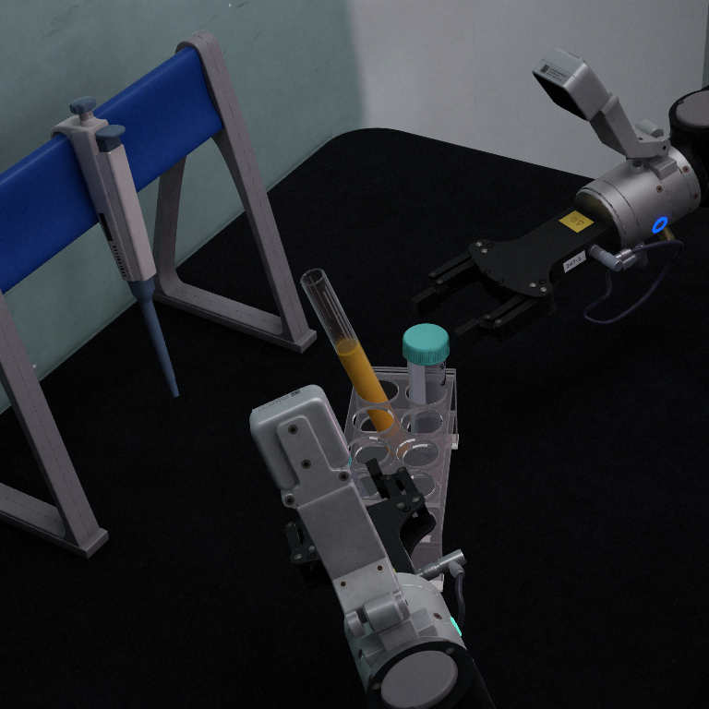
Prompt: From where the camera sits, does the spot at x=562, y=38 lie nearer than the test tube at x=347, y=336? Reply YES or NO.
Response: NO

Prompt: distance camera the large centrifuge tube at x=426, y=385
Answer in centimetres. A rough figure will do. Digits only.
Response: 118

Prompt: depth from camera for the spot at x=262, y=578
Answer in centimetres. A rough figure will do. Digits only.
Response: 115

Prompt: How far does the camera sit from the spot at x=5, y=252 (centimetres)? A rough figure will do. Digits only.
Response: 110

